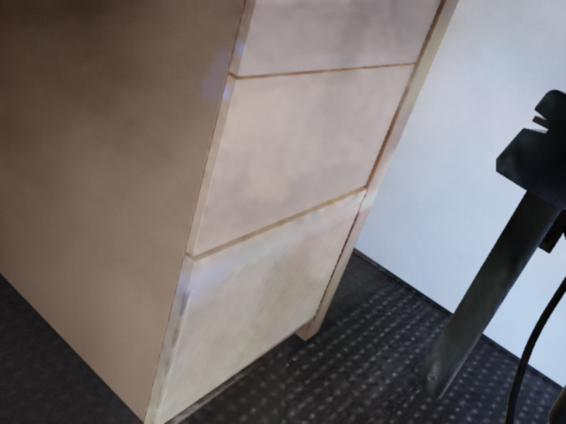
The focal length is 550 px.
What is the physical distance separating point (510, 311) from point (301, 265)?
60.1 cm

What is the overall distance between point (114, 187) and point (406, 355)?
737 mm

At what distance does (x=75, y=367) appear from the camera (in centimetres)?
89.0

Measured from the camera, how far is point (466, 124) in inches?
46.41

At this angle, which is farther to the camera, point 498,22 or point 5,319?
point 498,22

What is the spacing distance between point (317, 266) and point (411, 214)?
0.460m

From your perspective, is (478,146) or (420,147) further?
(420,147)

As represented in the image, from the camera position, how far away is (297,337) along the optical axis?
109.8cm

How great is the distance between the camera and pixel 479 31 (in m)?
1.119

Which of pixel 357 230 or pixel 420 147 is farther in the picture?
pixel 420 147

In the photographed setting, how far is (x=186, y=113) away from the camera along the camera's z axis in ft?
1.867

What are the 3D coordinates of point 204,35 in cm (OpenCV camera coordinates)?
(-7.5, -16.9, 52.8)

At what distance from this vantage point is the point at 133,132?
2.062 ft

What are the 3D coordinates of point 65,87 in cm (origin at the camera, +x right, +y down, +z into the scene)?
(-27.2, -15.6, 68.8)

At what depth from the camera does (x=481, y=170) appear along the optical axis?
118.2 cm

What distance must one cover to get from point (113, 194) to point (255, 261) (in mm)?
201

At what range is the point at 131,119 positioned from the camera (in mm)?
625
